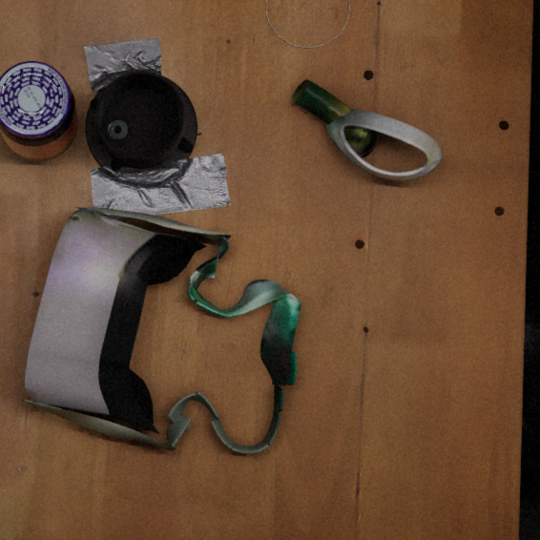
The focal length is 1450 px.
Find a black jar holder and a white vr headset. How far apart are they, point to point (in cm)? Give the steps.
Black jar holder: pixel (157, 104), depth ≈ 135.4 cm
White vr headset: pixel (60, 350), depth ≈ 124.9 cm
Gap in the image plane ≈ 23.6 cm
Depth gap = 135.4 - 124.9 = 10.5 cm
Straight-line distance = √(gap in the image plane² + depth gap²) = √(23.6² + 10.5²) = 25.8 cm
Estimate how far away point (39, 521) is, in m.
1.309
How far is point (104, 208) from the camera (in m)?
1.313
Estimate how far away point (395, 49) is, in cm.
135.6
